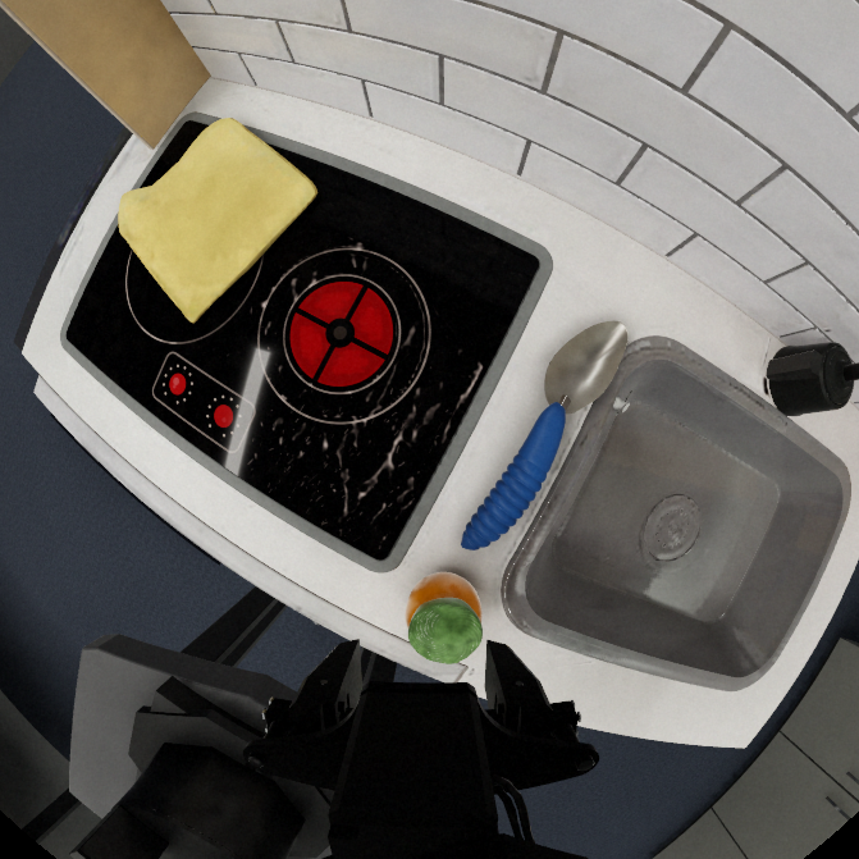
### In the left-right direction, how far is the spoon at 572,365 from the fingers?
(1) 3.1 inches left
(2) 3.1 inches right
2

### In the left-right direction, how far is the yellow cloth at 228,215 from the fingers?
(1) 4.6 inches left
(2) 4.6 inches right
1

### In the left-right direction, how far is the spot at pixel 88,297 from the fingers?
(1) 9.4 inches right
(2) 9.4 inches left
2

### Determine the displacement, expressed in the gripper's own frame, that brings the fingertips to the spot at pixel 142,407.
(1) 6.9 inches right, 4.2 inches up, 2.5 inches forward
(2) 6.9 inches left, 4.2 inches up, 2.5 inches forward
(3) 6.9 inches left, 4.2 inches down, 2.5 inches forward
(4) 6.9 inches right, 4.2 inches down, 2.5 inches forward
2

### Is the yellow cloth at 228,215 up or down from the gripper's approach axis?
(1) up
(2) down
1

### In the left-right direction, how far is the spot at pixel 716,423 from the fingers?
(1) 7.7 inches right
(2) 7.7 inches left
1

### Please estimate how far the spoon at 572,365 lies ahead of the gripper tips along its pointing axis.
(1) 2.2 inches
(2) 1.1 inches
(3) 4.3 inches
1

